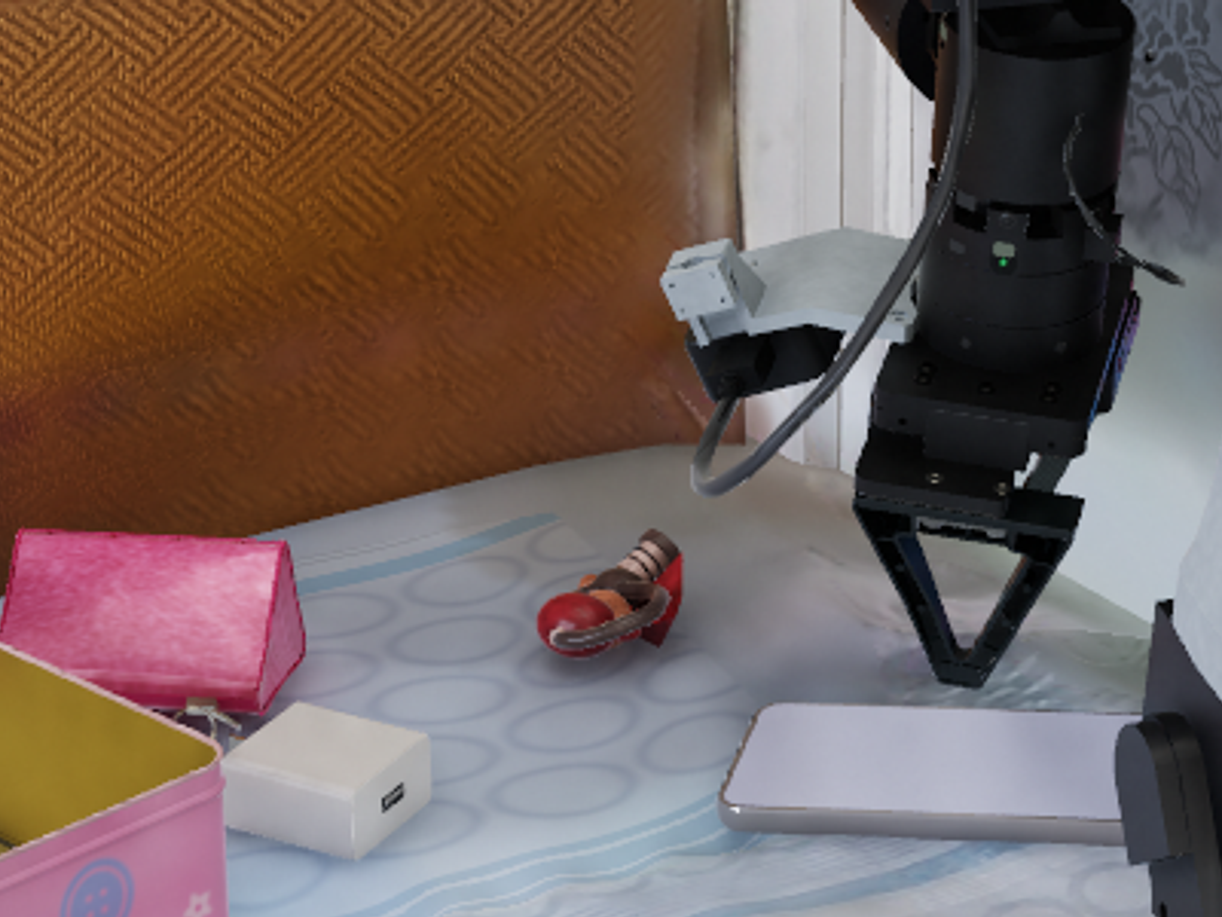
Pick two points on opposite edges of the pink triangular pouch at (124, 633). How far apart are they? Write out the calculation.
True size ≈ 10.4 cm
Edges: (0, 627), (305, 642)
Apparent size = √((305 - 0)² + (642 - 627)²) = 305 px
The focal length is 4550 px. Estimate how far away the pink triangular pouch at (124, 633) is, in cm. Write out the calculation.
Distance from the camera = focal length × true size / apparent size = 4550 × 10.4 / 305 = 155.1 cm
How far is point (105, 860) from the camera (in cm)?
129.7
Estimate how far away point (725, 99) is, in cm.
171.2
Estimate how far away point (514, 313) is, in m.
1.692
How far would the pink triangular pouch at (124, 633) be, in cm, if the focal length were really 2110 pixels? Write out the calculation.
Distance from the camera = focal length × true size / apparent size = 2110 × 10.4 / 305 = 71.9 cm
